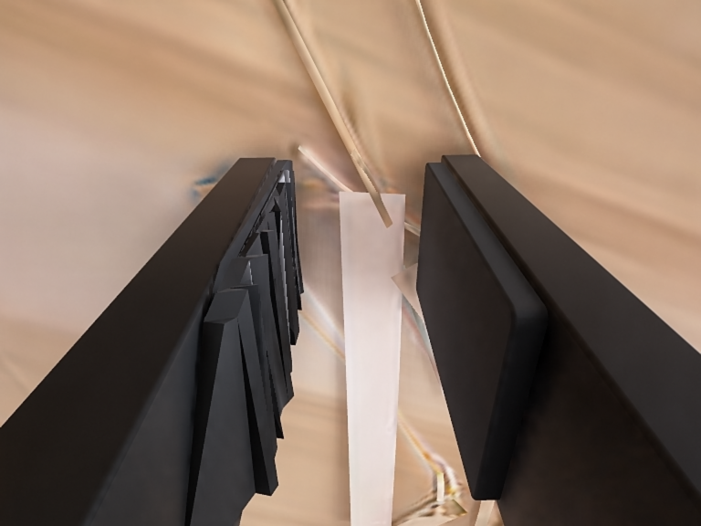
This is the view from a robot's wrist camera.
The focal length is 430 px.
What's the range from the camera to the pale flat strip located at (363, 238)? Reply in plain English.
It's roughly 0.086 m from the lens.
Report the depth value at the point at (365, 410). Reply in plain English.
Somewhere near 0.110 m.
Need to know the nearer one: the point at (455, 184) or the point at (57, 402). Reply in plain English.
The point at (57, 402) is the nearer one.
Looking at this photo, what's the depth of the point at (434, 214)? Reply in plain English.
I'd estimate 0.068 m.
